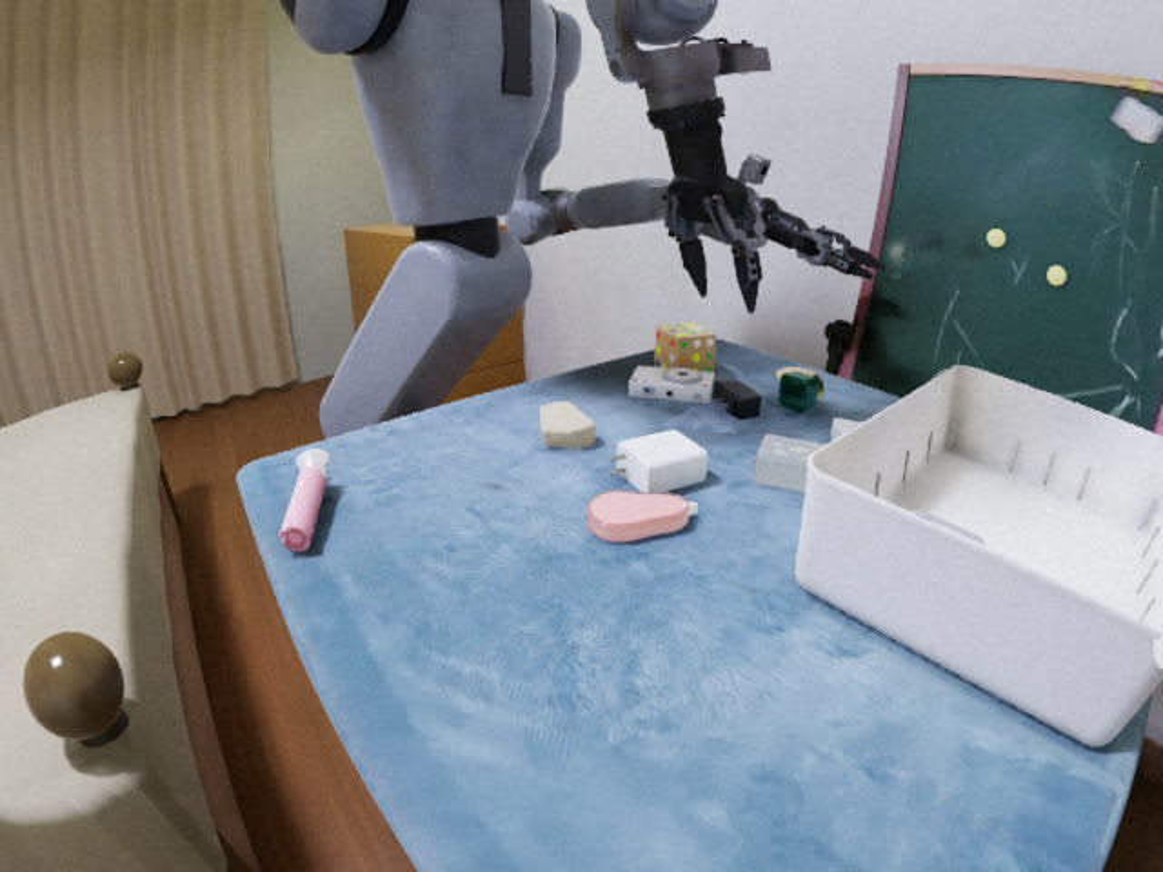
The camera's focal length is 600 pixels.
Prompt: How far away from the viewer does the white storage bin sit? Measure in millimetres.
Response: From the viewpoint of this photo, the white storage bin is 202 millimetres away.

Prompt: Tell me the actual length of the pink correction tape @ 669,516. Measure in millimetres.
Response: The actual length of the pink correction tape @ 669,516 is close to 74 millimetres.

